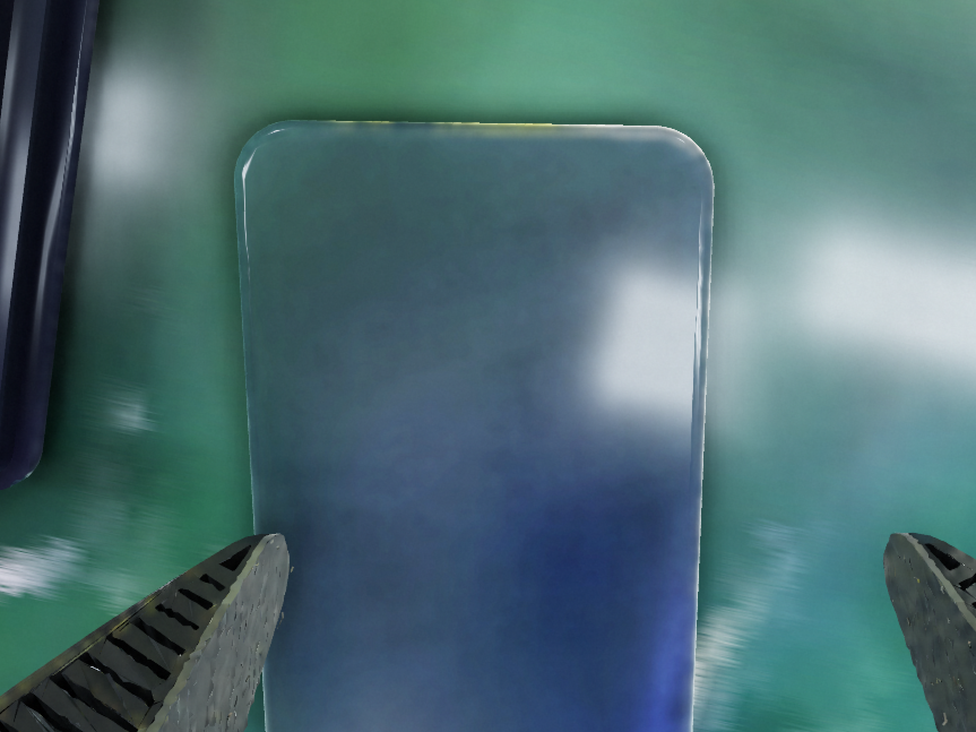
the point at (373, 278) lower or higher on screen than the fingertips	higher
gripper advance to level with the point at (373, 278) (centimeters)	0.9
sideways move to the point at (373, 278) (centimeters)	3.5 to the left
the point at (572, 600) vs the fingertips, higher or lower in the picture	lower
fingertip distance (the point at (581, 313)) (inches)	1.1
